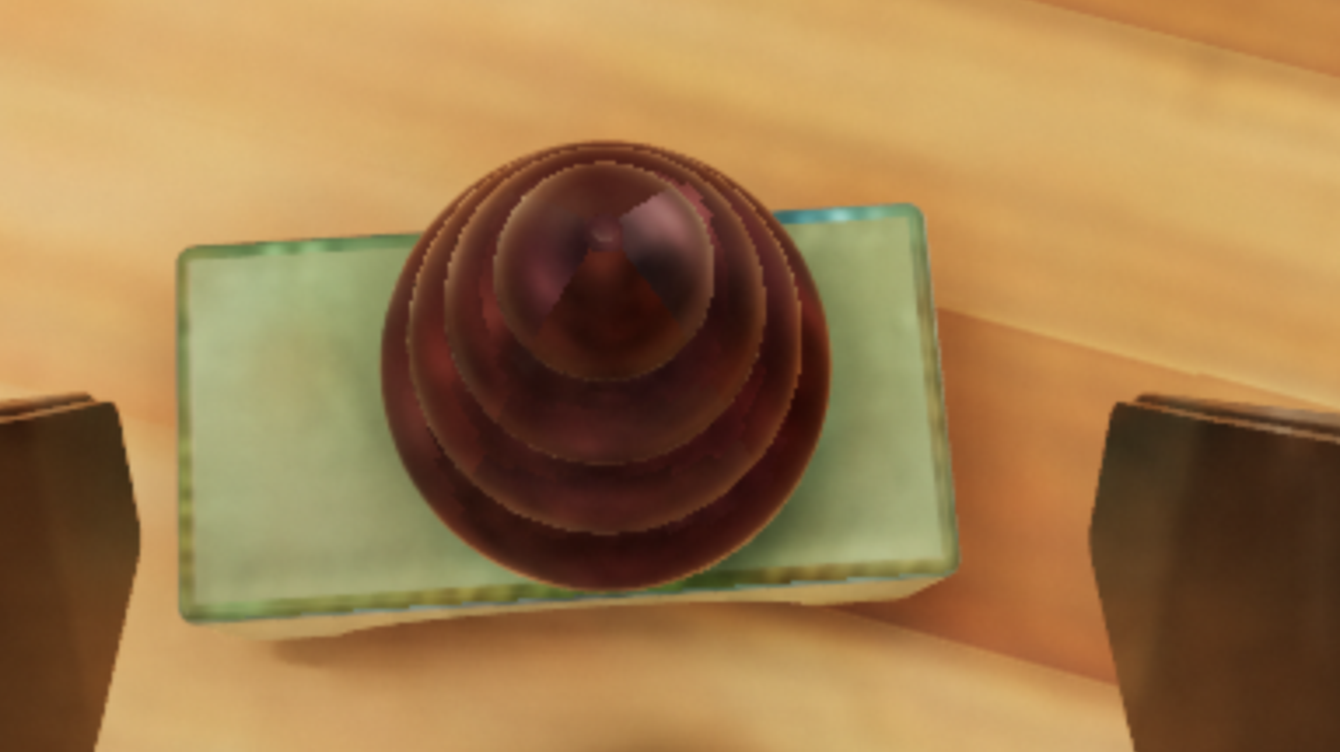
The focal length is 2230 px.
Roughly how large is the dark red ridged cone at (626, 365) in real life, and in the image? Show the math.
Real size ≈ 3.4 cm
Endpoints: (378, 365), (832, 365)
Apparent size = 832 - 378 = 454 px
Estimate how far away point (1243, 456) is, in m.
0.097
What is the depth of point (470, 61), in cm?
21.4
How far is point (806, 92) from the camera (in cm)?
21.3
